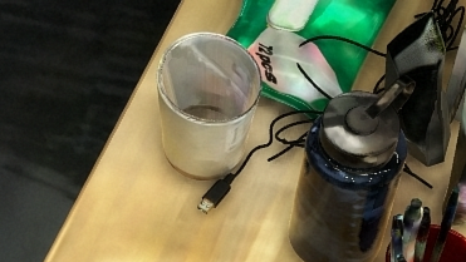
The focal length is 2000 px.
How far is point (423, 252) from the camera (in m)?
1.879
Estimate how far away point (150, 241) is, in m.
1.933
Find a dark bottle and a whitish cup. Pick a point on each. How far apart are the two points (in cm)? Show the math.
Dark bottle: at (335, 212), depth: about 181.8 cm
Whitish cup: at (217, 77), depth: about 193.7 cm
Offset across the image: about 17.4 cm
Depth offset = 193.7 - 181.8 = 11.9 cm
Total distance = sqrt(offset across the image^2 + depth offset^2) = sqrt(17.4^2 + 11.9^2) = 21.1 cm
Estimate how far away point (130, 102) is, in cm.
200.6
